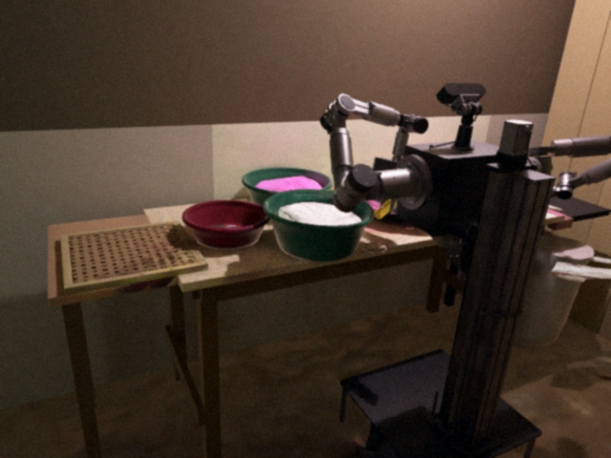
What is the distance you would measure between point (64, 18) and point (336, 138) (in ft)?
3.395

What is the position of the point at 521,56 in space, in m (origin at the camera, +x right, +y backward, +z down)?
(1.191, -2.595, -0.949)

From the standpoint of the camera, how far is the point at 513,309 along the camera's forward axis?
51.58 inches

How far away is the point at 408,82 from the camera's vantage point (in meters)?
2.318

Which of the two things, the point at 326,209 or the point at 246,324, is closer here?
the point at 326,209

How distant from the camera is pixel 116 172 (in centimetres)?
185.1

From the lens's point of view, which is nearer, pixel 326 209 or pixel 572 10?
pixel 326 209

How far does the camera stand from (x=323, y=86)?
2119 mm

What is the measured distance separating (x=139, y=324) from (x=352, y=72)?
1506mm

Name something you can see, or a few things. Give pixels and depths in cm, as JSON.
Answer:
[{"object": "lattice tray", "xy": [80, 284], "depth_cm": 130.2}, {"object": "dark red container", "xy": [233, 215], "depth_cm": 180.8}]

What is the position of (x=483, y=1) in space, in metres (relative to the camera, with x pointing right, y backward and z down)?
(0.888, -2.348, -1.135)

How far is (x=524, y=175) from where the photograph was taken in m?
1.195

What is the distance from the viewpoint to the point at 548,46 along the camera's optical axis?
2658 millimetres

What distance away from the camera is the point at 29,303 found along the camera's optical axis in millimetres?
1879

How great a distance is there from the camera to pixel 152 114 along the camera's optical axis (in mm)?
1834

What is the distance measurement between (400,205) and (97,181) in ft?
3.829

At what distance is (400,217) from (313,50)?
963 millimetres

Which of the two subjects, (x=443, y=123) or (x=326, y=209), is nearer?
(x=326, y=209)
